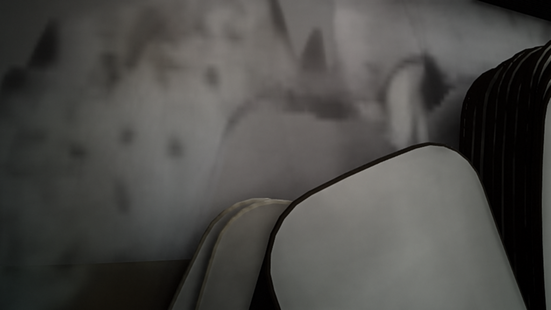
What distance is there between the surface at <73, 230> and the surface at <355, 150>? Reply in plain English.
Somewhere around 4.1 inches.

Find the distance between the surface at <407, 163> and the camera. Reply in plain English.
Roughly 6.5 inches from the viewpoint.

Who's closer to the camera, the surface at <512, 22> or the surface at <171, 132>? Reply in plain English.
Should be the surface at <171, 132>.

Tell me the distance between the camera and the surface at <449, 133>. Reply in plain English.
Approximately 9.7 inches.

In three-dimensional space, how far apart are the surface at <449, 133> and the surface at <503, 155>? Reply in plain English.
It comes to 1.4 inches.

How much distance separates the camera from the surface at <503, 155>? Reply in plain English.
8.3 inches from the camera.

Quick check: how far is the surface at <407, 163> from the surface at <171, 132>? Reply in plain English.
~3.2 inches

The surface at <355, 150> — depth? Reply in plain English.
It's about 9.0 inches away.

